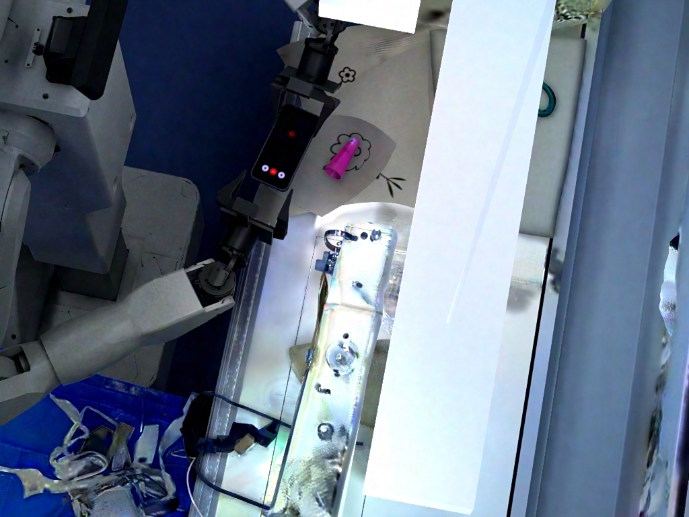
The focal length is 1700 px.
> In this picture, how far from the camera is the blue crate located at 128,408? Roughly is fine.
3.3 m
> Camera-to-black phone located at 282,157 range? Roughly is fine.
3.1 m
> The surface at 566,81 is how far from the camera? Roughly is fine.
3.3 m
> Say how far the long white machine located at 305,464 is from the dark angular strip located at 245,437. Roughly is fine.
0.3 m
